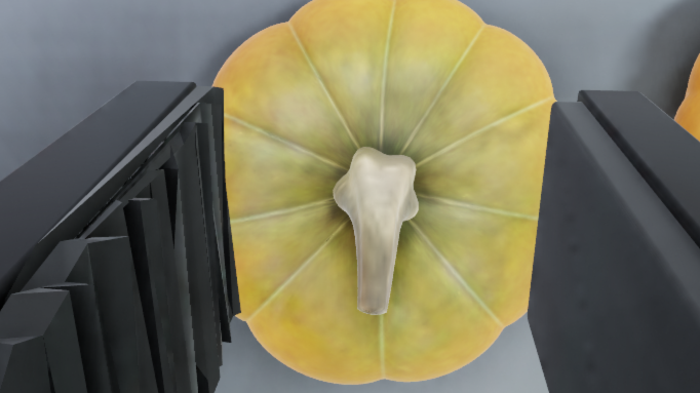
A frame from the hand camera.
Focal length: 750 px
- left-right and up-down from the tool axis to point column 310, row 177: 1.4 centimeters left, 1.6 centimeters down.
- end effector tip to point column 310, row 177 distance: 5.4 centimeters.
